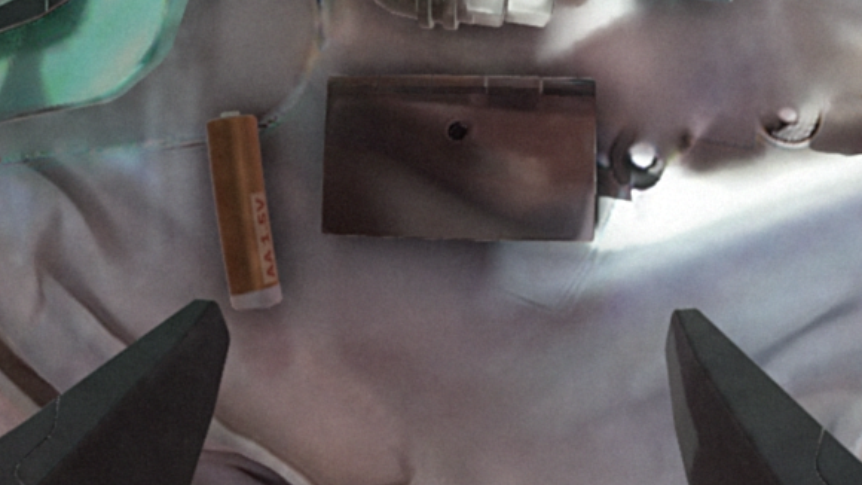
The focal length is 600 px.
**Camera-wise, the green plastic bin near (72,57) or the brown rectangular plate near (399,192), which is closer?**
the green plastic bin

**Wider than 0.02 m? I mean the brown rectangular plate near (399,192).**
yep

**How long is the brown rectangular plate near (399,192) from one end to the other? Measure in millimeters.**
67 mm

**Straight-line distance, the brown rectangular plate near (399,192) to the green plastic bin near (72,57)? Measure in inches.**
3.2 in

